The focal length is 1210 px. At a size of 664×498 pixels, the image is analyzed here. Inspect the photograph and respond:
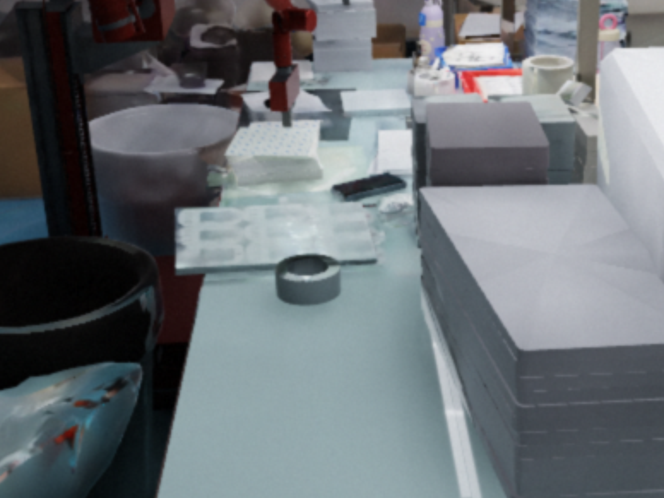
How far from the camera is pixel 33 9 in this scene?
118.78 inches

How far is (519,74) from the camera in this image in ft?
10.71

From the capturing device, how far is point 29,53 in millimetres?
3074

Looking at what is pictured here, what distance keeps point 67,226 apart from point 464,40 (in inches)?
53.89

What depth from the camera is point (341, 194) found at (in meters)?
2.63

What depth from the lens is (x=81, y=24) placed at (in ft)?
10.18

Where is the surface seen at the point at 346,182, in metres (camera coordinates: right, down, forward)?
(0.033, -0.149, 2.692)

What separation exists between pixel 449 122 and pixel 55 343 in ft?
3.21

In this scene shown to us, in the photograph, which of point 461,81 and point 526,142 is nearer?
point 526,142

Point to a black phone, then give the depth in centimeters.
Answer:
[365,189], 264.8 centimeters

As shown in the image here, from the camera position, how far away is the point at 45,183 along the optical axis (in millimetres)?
3201

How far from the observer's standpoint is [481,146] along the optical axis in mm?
2012

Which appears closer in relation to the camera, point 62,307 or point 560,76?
point 560,76

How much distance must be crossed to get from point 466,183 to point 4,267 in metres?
1.37

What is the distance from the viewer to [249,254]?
7.719 feet

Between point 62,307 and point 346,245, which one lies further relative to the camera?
point 62,307

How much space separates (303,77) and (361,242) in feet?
4.14

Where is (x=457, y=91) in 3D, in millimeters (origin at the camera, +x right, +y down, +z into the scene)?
(347, -435, 3323)
